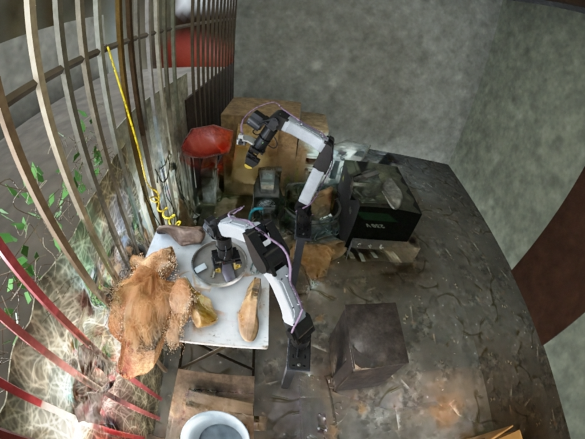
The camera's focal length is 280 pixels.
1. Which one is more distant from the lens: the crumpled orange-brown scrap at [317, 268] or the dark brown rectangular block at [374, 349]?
The crumpled orange-brown scrap.
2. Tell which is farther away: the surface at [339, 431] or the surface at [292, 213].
The surface at [292, 213].
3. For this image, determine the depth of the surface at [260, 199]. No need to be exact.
190 cm.
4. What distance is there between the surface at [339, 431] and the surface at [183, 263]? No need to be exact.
119 cm.
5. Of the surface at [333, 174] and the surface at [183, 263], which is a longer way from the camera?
The surface at [333, 174].
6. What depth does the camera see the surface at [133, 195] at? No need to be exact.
118 cm.
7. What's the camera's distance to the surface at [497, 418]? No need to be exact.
114 cm.
